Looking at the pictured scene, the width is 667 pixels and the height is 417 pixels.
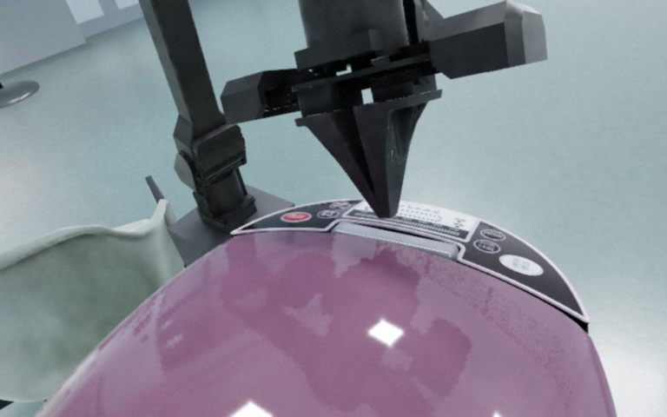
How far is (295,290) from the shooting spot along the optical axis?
245 millimetres

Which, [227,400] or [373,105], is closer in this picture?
[227,400]

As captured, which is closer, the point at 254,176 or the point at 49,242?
the point at 49,242

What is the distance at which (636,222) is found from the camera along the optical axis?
4.997ft

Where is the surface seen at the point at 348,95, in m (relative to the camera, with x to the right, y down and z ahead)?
(0.009, -0.066, 0.266)

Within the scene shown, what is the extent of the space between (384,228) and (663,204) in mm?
1680

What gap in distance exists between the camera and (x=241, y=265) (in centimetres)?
27.4

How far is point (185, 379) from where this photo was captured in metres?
0.203

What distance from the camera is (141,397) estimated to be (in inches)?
7.83

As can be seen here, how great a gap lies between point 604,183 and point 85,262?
5.649 feet

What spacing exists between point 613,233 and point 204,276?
1589mm

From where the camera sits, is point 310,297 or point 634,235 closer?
point 310,297

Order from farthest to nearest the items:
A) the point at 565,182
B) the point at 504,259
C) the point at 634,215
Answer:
the point at 565,182
the point at 634,215
the point at 504,259

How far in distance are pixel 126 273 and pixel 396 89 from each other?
649 mm

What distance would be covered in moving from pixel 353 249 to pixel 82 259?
1.798ft

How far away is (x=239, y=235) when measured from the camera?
1.035 feet

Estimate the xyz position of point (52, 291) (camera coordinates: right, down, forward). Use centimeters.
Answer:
(-39.7, 11.7, 64.3)

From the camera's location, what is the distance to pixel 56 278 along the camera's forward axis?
64.1 cm

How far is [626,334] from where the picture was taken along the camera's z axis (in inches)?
48.08

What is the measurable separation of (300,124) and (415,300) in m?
0.117

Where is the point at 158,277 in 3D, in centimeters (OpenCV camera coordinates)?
(-32.0, 12.6, 83.1)

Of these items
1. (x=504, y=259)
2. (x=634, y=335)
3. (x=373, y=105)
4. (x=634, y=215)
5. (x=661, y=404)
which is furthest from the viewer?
(x=634, y=215)

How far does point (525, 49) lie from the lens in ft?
0.633
